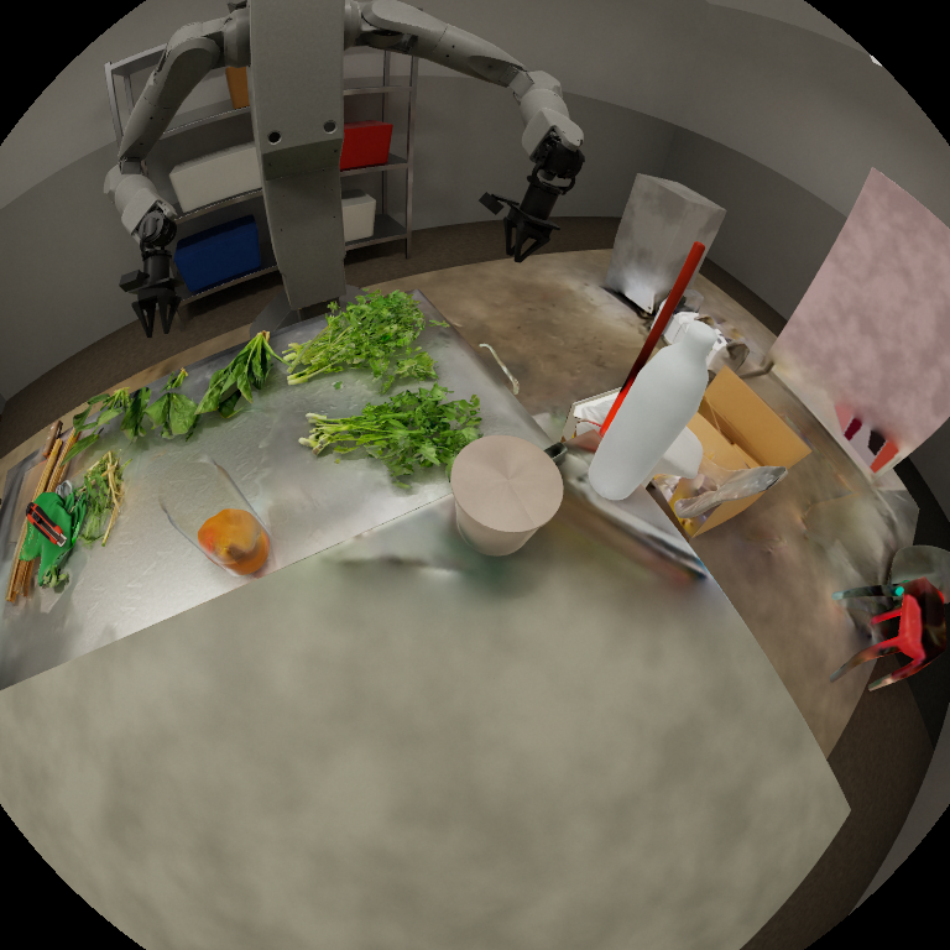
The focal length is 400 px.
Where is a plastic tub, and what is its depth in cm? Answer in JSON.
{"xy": [523, 489], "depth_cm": 37.5}
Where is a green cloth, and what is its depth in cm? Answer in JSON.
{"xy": [51, 552], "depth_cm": 41.2}
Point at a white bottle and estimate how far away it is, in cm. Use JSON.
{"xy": [682, 366], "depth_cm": 31.8}
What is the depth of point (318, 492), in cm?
57.5
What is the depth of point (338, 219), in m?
0.82
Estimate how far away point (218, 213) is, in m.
1.69
